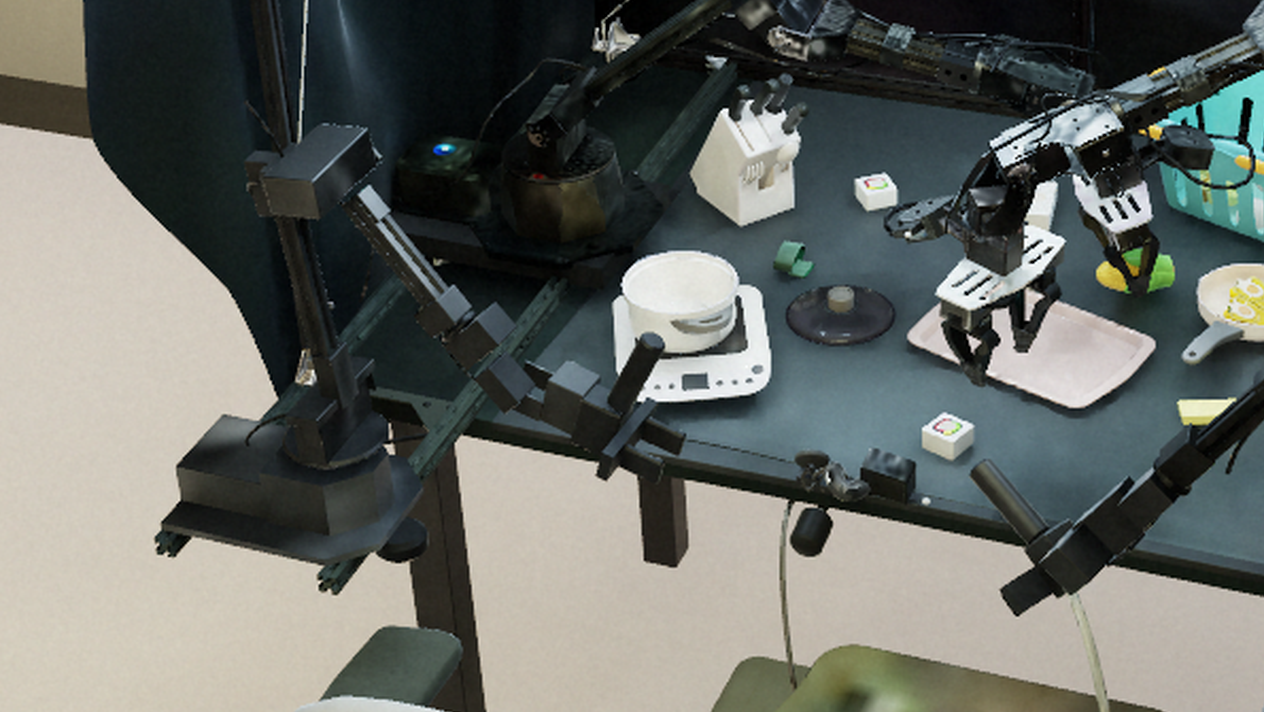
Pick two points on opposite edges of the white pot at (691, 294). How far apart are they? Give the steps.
True span ≈ 11.1 cm
Edge pixels: (625, 301), (735, 301)
Span in pixels = 735 - 625 = 110 px
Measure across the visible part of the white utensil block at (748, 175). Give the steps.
True span ≈ 13.2 cm
Edge pixels: (728, 216), (780, 112)
Span in pixels = sqrt((780 - 728)^2 + (216 - 112)^2) = 116 px
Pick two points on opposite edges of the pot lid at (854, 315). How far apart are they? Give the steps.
True span ≈ 11.5 cm
Edge pixels: (786, 315), (896, 315)
Span in pixels = 896 - 786 = 110 px
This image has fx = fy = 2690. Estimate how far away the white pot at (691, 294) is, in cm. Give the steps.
Distance from the camera = focal length * true span / span in pixels = 2690 * 11.1 / 110 = 271.4 cm
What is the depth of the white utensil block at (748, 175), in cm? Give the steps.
Distance from the camera = focal length * true span / span in pixels = 2690 * 13.2 / 116 = 306.1 cm
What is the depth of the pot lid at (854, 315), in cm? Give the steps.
Distance from the camera = focal length * true span / span in pixels = 2690 * 11.5 / 110 = 281.2 cm
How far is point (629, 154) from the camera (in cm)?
314.5
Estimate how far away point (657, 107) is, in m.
3.238
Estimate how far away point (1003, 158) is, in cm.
241.2
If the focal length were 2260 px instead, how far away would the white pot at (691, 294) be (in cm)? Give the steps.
Distance from the camera = focal length * true span / span in pixels = 2260 * 11.1 / 110 = 228.1 cm
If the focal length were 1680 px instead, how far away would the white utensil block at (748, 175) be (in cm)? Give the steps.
Distance from the camera = focal length * true span / span in pixels = 1680 * 13.2 / 116 = 191.2 cm
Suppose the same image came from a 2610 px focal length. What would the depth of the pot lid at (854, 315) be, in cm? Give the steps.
Distance from the camera = focal length * true span / span in pixels = 2610 * 11.5 / 110 = 272.9 cm
